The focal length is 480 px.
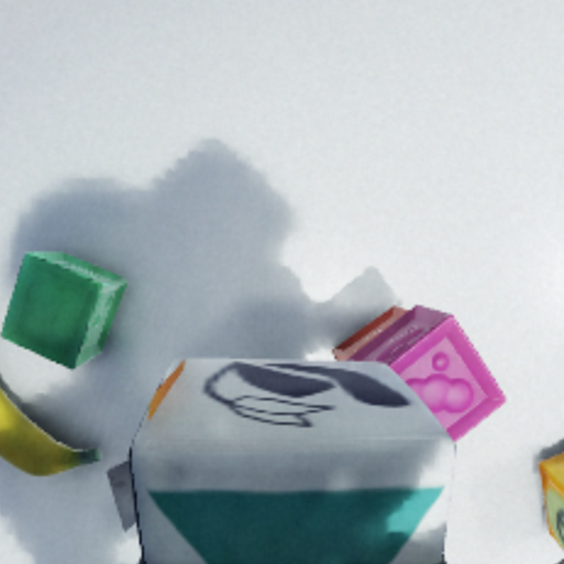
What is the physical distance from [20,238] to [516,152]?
350 mm

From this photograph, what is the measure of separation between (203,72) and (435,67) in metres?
0.15

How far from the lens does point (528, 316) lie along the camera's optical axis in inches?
12.53

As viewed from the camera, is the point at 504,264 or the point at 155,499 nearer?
the point at 155,499

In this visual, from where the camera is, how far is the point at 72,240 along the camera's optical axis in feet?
1.01

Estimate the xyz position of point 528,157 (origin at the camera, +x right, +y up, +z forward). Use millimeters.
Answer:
(174, 100, 313)

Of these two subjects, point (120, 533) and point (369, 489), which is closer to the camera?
point (369, 489)

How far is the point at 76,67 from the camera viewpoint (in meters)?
0.30

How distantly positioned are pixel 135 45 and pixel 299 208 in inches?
6.48

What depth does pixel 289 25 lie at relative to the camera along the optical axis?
0.30 meters

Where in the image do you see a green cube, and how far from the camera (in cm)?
(47, 299), 25.7 cm

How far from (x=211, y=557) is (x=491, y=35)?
37.2cm

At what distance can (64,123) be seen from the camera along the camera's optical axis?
30.4 centimetres

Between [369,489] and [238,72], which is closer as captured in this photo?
[369,489]

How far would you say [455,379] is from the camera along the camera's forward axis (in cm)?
21.2

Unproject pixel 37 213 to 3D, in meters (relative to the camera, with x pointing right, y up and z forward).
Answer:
(-0.166, 0.056, 0.306)

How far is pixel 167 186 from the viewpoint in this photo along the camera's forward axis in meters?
0.31

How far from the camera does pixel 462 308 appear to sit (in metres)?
0.32
